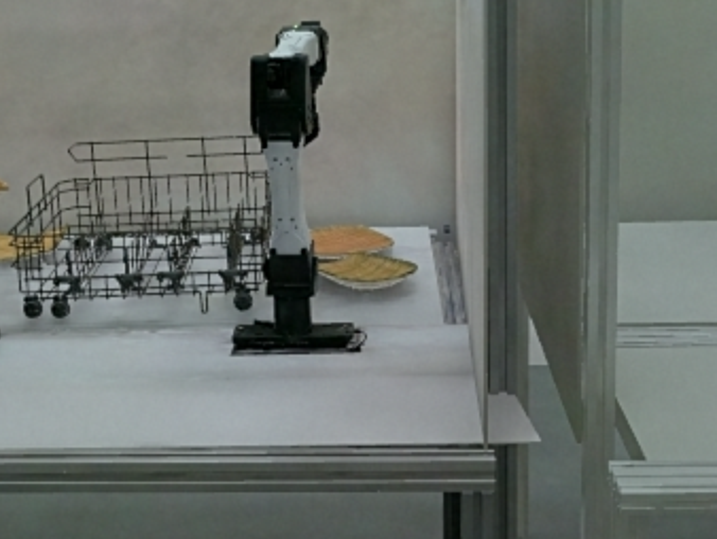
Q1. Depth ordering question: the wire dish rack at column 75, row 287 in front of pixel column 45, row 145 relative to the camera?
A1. Yes.

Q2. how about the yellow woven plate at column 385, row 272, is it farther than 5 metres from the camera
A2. No.

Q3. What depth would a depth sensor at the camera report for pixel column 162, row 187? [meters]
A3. 2.81 metres.

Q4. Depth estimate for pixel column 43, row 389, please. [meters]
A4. 1.86 metres.

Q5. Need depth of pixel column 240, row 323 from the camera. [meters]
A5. 2.15 metres.

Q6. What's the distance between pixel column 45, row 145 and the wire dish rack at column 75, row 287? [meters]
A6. 0.72 metres.

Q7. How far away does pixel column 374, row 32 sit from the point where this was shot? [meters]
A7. 2.70 metres.

